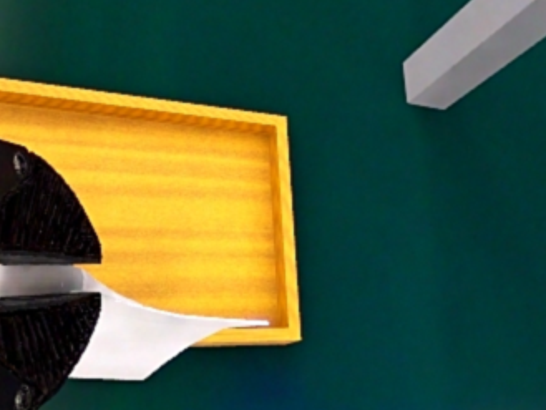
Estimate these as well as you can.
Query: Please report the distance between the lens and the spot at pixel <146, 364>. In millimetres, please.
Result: 338
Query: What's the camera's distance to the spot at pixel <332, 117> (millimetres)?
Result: 491
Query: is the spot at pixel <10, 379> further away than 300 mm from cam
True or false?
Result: False
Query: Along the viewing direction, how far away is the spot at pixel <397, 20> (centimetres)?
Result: 55
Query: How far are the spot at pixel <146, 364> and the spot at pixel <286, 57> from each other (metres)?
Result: 0.27
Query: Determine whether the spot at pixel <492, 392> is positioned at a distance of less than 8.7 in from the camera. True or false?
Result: False
